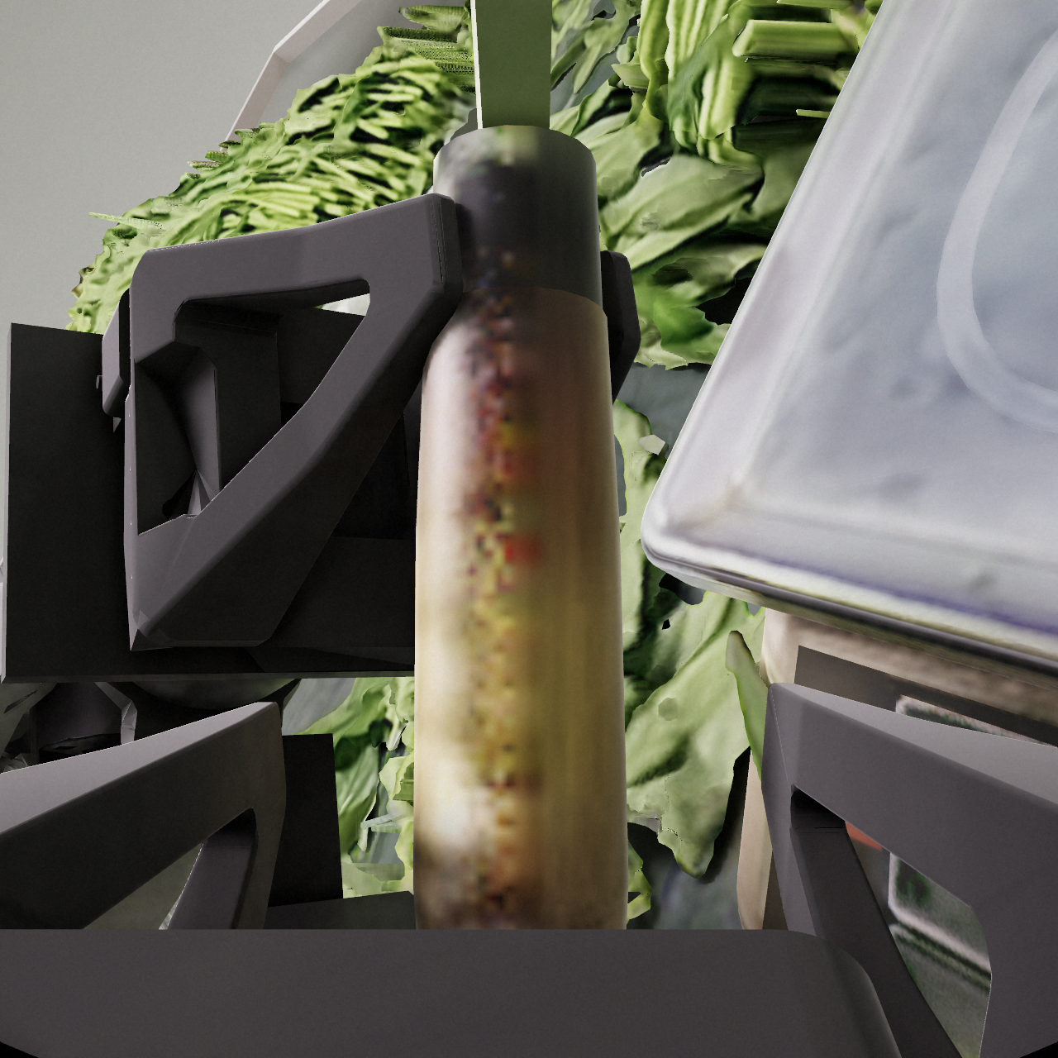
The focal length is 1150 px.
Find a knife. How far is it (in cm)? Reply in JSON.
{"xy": [523, 636], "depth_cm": 13.1}
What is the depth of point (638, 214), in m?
0.554
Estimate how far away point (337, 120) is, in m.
1.047
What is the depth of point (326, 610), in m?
0.199
